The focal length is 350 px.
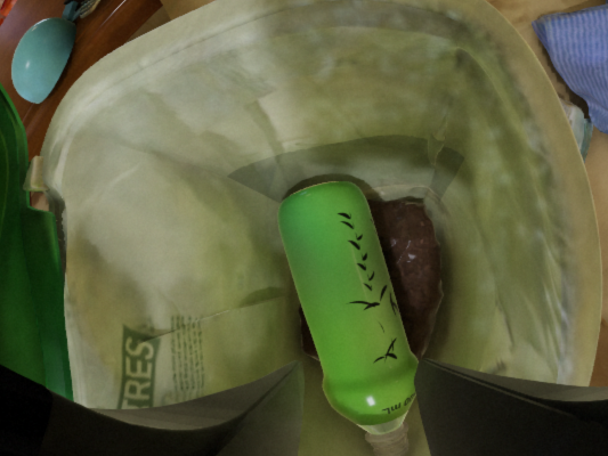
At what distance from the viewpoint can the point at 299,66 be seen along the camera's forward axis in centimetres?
11.3

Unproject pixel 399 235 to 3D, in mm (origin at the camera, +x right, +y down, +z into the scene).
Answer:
(71, 5, 252)

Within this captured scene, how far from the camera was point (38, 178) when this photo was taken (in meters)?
0.109

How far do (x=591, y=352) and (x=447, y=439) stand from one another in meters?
0.054

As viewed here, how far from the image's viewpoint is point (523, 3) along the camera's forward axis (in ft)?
0.823

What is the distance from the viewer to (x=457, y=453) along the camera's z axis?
0.197 feet

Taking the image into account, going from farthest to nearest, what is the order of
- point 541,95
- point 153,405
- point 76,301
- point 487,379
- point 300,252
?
point 300,252 > point 153,405 > point 76,301 > point 541,95 > point 487,379

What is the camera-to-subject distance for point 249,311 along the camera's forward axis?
0.683 feet

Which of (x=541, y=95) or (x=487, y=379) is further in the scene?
(x=541, y=95)

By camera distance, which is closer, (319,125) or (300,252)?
(319,125)

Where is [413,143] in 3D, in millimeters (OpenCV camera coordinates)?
(61, -49, 186)

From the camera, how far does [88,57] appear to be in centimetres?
24.0

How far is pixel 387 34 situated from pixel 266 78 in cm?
4.7

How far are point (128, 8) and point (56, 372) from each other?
0.267m

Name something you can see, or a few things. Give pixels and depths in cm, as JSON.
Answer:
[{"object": "teal utensil", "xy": [53, 47], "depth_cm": 20.8}]

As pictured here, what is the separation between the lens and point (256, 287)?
22.2cm

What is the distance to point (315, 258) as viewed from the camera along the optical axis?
0.668ft

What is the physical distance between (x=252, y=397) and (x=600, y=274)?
99 mm
